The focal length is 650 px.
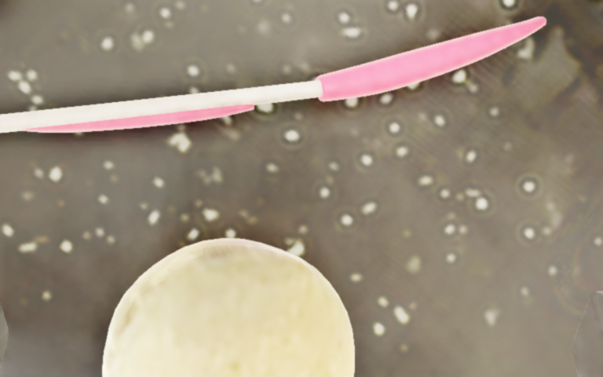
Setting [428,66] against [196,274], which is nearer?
[196,274]

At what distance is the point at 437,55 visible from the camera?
219 mm

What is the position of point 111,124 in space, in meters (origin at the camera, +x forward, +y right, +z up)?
(0.217, -0.063, 0.021)

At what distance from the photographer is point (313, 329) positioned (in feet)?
0.631

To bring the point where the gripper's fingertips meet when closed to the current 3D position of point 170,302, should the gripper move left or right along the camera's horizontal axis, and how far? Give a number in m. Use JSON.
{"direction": "left", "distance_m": 0.036}

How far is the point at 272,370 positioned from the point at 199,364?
2.0 centimetres

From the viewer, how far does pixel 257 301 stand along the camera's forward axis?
0.618ft

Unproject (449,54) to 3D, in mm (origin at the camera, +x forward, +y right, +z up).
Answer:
(219, 50, 45)

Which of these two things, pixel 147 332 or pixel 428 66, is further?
pixel 428 66

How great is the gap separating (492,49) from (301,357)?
12.1 cm

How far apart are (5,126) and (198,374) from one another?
102 millimetres

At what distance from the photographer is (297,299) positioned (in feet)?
0.636

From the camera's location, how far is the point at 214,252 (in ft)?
0.659

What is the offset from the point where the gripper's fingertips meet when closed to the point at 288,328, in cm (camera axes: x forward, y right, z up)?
(7.6, -0.2, -1.9)

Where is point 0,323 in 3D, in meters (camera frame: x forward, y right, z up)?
(0.111, -0.051, -0.023)

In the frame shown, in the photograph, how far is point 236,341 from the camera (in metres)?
0.182

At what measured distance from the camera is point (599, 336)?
0.347ft

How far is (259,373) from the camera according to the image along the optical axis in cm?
18.2

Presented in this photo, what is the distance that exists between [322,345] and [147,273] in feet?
0.196

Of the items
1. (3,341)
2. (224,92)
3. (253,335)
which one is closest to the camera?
(3,341)

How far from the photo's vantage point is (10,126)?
0.691 feet

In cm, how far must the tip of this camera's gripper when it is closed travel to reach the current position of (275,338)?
7.7

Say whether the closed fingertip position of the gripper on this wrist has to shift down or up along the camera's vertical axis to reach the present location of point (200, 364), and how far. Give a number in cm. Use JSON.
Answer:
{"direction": "down", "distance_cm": 2.8}

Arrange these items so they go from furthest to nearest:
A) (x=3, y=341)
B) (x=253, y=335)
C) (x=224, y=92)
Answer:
(x=224, y=92) → (x=253, y=335) → (x=3, y=341)

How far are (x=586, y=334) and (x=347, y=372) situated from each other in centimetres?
10.4

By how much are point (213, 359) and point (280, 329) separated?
2.0 centimetres
